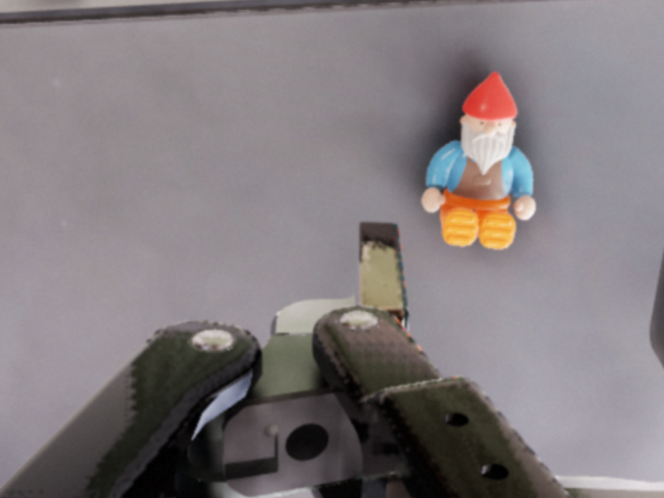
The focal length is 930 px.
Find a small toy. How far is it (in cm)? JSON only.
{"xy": [467, 174], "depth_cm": 20.4}
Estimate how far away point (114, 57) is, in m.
0.20
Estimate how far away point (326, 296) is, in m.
0.23
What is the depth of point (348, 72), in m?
0.20
